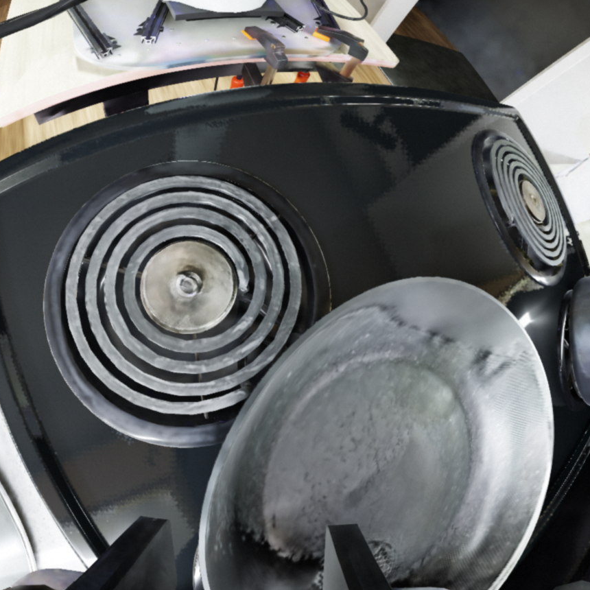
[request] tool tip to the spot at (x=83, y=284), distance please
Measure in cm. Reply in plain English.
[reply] From the end effector fingertips to the spot at (x=83, y=284) it is 18.6 centimetres.
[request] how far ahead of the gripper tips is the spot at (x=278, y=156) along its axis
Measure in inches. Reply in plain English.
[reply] The forward offset of the spot at (x=278, y=156) from the gripper's fingertips along the gripper's pointing direction is 5.1 inches.
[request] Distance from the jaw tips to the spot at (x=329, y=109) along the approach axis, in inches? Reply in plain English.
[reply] Moving straight along its axis, the tool tip reaches the level of the spot at (x=329, y=109) after 5.6 inches.
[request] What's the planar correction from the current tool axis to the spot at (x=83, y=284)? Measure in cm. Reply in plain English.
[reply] Aligning the claw with the spot at (x=83, y=284) in gripper coordinates takes 11.7 centimetres left and 9.9 centimetres up.
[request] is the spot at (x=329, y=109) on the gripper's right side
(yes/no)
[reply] yes
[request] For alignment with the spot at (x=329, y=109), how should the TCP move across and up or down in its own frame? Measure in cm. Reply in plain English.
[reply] The in-plane displacement from the gripper axis to the spot at (x=329, y=109) amounts to 5.6 centimetres right and 27.3 centimetres up.
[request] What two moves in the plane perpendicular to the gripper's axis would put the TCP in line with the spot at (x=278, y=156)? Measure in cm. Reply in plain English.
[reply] To line the gripper up with the spot at (x=278, y=156) in its own frame, it should move 1.0 centimetres right and 20.5 centimetres up.
